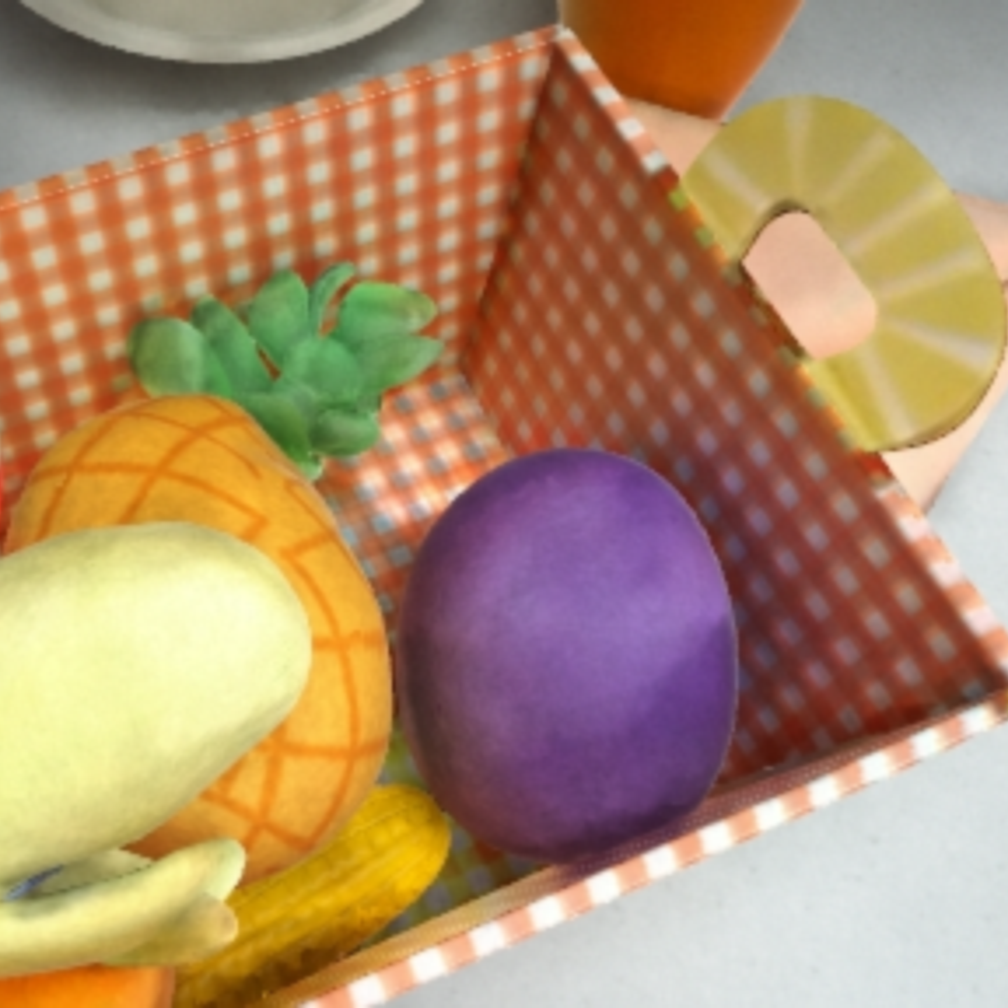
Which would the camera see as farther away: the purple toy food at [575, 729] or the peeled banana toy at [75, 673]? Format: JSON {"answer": "purple toy food"}
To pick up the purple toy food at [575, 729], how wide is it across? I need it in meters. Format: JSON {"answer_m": 0.07}
